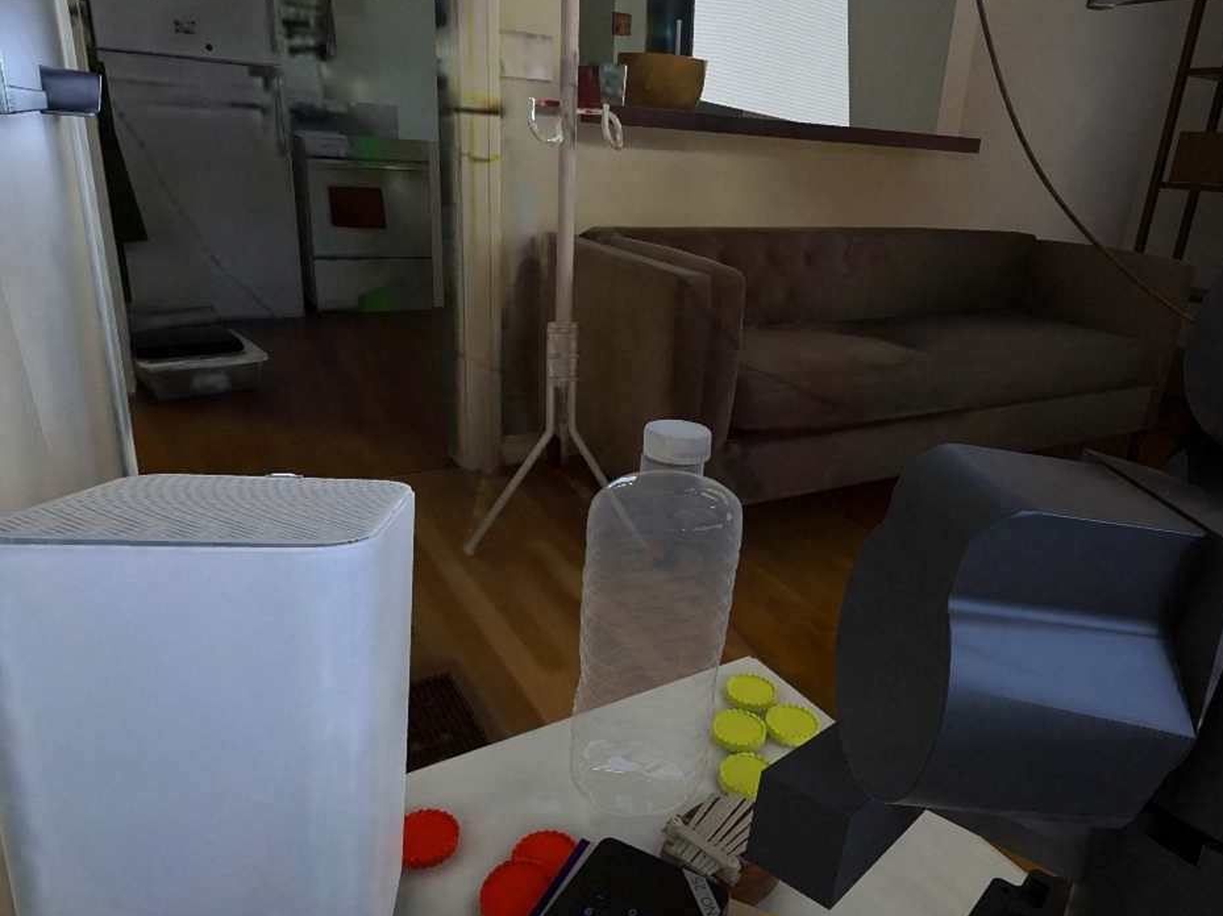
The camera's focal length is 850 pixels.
From the lens, the red disc at pixel column 431, row 832 is about 394 mm away.
The breadth of the clear bottle at pixel column 633, row 770 is about 68 mm.
Looking at the yellow disc at pixel column 787, row 724 and the clear bottle at pixel column 633, row 770, what sits nearer the lens is the clear bottle.
